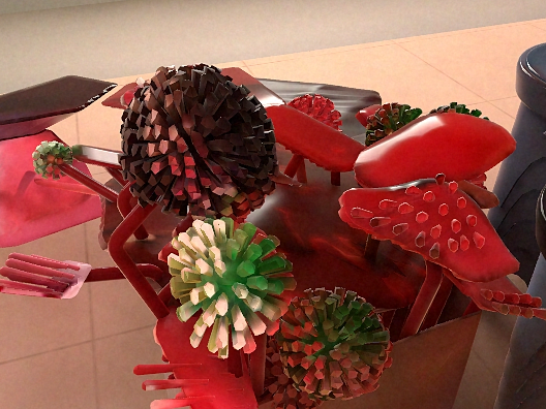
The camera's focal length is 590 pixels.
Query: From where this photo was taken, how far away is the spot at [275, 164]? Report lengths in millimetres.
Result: 453
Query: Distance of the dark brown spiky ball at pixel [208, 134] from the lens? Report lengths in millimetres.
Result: 407
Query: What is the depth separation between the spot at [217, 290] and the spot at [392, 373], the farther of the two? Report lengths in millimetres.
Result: 159
